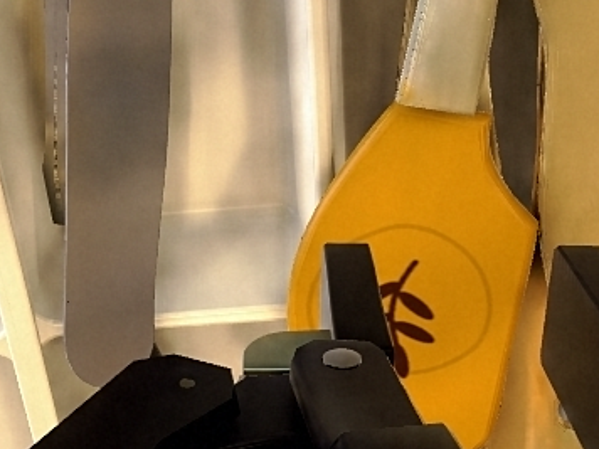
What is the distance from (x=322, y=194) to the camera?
0.30m

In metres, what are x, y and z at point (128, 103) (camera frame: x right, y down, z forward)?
(-0.046, -0.032, 0.286)

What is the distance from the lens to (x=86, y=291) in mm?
301

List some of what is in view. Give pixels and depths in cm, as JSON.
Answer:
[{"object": "black handled utensil", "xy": [106, 327], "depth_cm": 30.8}]

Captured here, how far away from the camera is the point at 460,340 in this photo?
11.95 inches

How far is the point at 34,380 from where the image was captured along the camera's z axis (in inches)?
12.76

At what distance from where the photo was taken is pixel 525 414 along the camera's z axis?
0.32 m

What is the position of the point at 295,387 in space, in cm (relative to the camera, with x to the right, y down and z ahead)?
(-0.1, 1.9, 12.3)

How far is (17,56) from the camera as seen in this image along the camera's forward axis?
1.015ft

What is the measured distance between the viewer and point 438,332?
303 millimetres

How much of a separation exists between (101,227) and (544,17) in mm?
129

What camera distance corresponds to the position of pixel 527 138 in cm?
34.0
